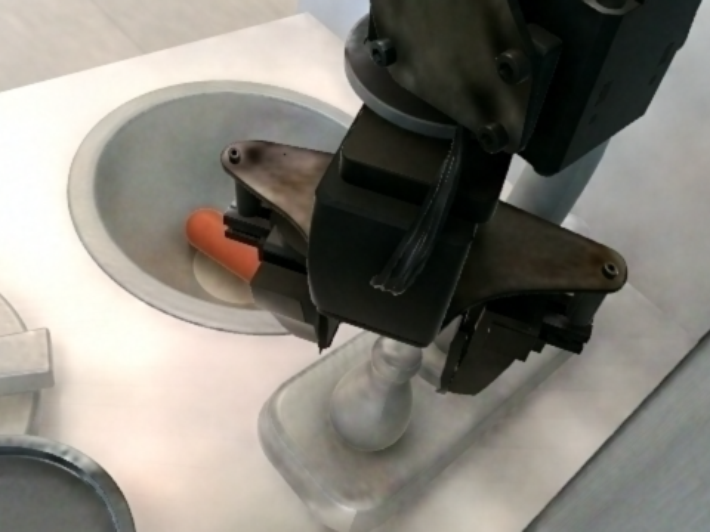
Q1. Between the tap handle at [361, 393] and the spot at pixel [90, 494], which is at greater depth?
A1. The tap handle at [361, 393].

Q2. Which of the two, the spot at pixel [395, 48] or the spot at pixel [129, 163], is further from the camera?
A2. The spot at pixel [129, 163].

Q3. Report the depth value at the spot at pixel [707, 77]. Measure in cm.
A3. ~27.9 cm.

